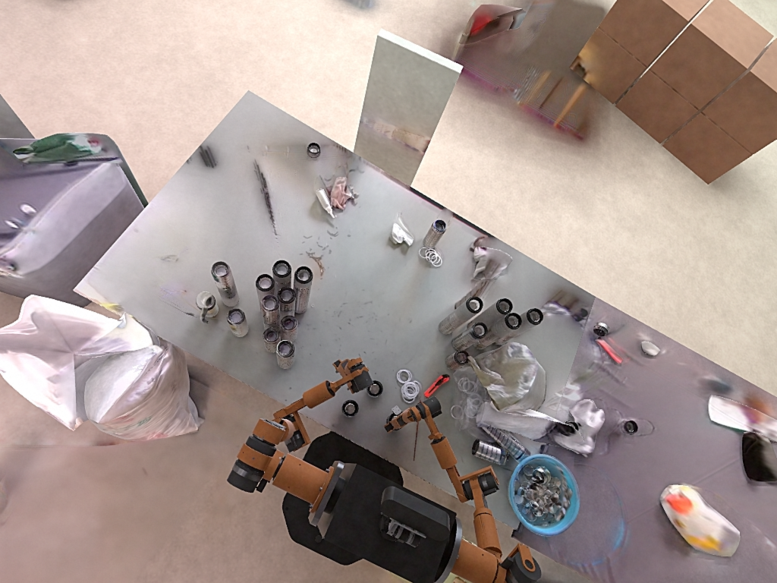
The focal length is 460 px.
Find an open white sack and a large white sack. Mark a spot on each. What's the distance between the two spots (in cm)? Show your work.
Open white sack: at (45, 360), depth ≈ 173.5 cm
Large white sack: at (124, 410), depth ≈ 173.2 cm
Difference in the image plane ≈ 35.3 cm
Depth difference = 173.5 - 173.2 = 0.3 cm
Distance = sqrt(difference in the image plane^2 + depth difference^2) = sqrt(35.3^2 + 0.3^2) = 35.3 cm
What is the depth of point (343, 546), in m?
1.063
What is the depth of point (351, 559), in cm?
199.2
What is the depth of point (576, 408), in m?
2.102
